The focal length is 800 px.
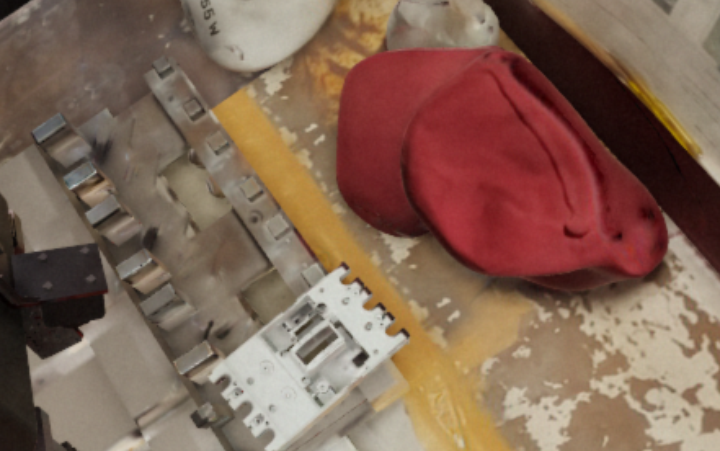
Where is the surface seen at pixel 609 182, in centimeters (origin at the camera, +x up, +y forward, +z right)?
(2.9, 56.8, 17.1)

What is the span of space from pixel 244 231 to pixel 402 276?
140 mm

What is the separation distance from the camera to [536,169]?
1.895 feet

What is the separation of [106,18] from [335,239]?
1.067ft

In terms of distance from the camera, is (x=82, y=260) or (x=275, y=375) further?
(x=275, y=375)

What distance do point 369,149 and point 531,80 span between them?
13.9cm

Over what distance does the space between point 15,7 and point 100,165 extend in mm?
1090

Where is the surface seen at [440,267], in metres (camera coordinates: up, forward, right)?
(-0.036, 0.690, 0.068)

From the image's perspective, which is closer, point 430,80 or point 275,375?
point 275,375

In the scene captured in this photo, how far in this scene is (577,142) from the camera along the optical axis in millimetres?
569

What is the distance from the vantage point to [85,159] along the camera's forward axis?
70.2 centimetres

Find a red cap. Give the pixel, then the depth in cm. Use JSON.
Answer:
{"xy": [506, 192], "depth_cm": 59.4}

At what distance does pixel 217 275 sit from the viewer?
2.167 ft

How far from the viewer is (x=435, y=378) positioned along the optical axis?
655mm

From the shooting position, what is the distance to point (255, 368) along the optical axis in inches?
22.50

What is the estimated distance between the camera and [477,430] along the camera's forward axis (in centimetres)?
64.3

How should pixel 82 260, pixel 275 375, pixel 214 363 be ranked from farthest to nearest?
pixel 214 363
pixel 275 375
pixel 82 260

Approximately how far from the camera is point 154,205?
0.683 meters
